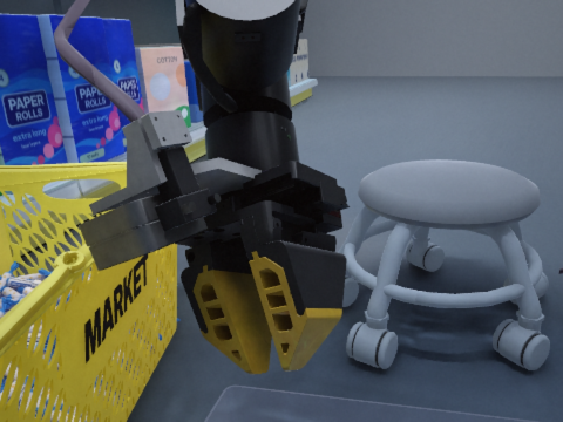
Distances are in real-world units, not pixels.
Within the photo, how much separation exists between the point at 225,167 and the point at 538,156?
59.32 inches

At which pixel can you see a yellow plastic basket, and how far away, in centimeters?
[90,337], 42.2 centimeters

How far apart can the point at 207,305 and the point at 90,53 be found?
1000 mm

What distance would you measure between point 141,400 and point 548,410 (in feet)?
1.440

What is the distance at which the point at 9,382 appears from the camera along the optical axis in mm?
313

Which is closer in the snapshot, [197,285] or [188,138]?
[188,138]

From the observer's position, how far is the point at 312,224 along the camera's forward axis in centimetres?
27.6

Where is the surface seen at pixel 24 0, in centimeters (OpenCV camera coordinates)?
(-80.3, -65.9, 157.0)

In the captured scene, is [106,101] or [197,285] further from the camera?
[106,101]

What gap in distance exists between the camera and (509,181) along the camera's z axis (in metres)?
0.604

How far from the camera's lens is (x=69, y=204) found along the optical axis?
684mm

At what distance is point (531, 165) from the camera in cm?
138.3

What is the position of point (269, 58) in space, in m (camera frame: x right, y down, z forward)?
(-0.006, -0.078, 0.249)

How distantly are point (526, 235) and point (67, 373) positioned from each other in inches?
32.86

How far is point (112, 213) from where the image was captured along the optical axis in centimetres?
21.2

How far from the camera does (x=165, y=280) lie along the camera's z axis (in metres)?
0.621

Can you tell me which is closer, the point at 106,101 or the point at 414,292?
the point at 414,292

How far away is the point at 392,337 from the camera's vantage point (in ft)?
1.838
